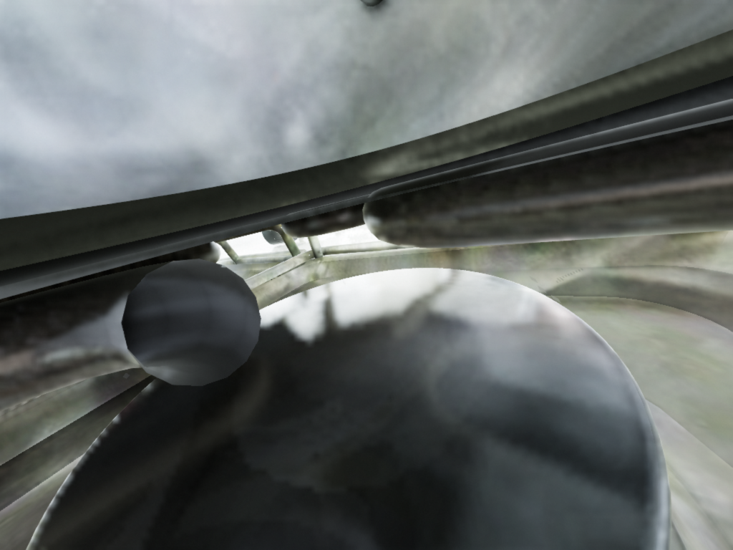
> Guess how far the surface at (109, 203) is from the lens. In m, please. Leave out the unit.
0.076
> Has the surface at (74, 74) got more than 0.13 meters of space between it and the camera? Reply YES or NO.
NO
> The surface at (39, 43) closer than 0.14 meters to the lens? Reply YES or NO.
YES
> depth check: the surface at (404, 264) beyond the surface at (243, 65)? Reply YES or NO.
YES
